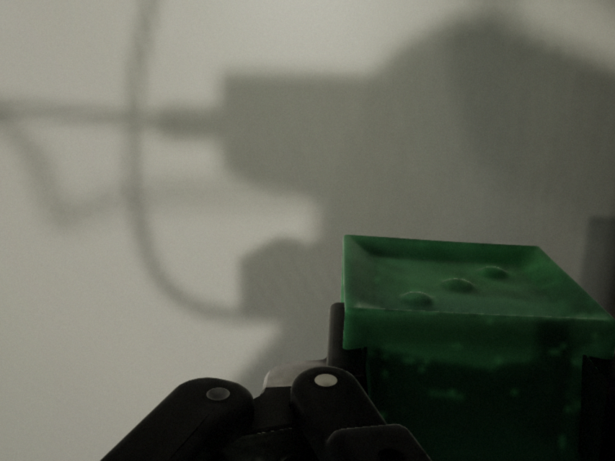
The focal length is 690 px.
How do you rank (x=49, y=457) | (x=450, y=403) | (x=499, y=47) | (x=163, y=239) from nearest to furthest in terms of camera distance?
1. (x=450, y=403)
2. (x=499, y=47)
3. (x=163, y=239)
4. (x=49, y=457)

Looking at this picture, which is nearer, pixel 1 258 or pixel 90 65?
pixel 90 65

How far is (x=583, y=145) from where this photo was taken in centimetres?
32.7

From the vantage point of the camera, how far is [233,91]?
0.32 metres

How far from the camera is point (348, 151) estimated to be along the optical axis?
1.081ft

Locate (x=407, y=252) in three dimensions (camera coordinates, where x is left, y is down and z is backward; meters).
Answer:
(-0.026, 0.006, -0.179)

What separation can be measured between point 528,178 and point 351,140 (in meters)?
0.09

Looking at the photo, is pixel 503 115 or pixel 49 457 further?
pixel 49 457

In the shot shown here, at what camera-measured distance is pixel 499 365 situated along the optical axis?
138 mm

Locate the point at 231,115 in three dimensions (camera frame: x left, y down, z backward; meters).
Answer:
(0.036, -0.054, -0.326)

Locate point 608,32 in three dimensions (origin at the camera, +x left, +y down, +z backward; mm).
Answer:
(-139, -92, -313)

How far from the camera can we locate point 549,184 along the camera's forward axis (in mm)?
333

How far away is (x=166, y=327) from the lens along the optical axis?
0.35 m

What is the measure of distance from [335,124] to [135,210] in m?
0.11

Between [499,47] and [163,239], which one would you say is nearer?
[499,47]

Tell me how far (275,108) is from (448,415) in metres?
0.21

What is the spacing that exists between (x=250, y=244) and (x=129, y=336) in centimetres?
8.0

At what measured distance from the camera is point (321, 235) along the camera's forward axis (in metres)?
0.34

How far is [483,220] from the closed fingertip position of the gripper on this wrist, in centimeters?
18.1

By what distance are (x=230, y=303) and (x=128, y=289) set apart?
5.2 cm

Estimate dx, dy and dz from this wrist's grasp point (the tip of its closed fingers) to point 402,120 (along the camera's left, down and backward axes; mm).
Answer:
(-10, -79, -158)

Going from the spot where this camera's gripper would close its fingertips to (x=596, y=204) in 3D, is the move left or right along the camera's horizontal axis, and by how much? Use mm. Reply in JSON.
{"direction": "right", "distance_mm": 108}

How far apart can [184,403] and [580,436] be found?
0.274ft

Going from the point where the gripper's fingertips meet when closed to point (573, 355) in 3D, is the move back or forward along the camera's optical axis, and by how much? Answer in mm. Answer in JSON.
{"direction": "back", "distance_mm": 29}

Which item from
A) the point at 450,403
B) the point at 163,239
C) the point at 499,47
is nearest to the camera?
the point at 450,403

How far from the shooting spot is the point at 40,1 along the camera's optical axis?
12.34 inches

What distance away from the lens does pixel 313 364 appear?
0.448 ft
